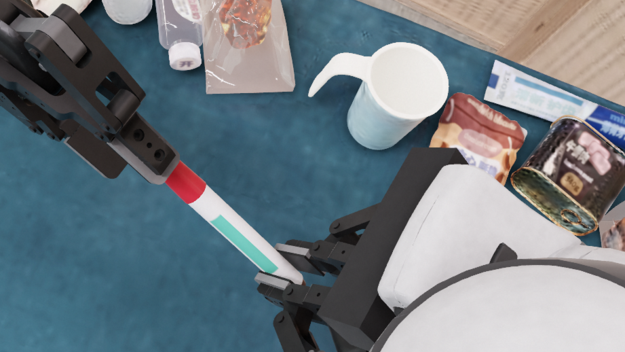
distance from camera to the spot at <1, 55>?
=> about 28.5 cm
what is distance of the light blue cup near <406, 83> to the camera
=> about 64.6 cm
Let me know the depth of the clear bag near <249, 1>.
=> about 62.5 cm
